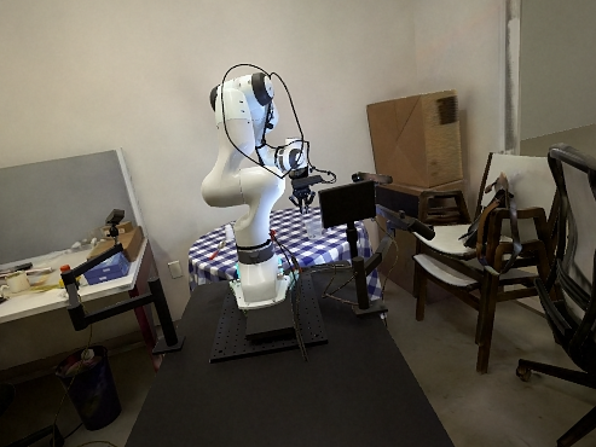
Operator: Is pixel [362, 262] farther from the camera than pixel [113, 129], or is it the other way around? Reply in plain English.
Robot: Pixel [113, 129] sits farther back.
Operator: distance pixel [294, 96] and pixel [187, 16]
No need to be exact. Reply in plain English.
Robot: Estimated: 78 cm.
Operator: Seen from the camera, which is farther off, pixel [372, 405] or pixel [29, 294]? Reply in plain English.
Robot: Pixel [29, 294], it's more distant.
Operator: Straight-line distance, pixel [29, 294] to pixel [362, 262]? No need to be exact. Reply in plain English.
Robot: It's about 152 cm.
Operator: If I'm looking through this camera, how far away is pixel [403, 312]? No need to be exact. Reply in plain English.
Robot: Looks like 228 cm.
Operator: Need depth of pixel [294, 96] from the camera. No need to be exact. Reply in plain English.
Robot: Roughly 230 cm.
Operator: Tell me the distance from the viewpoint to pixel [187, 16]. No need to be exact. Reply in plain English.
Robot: Looks like 200 cm.
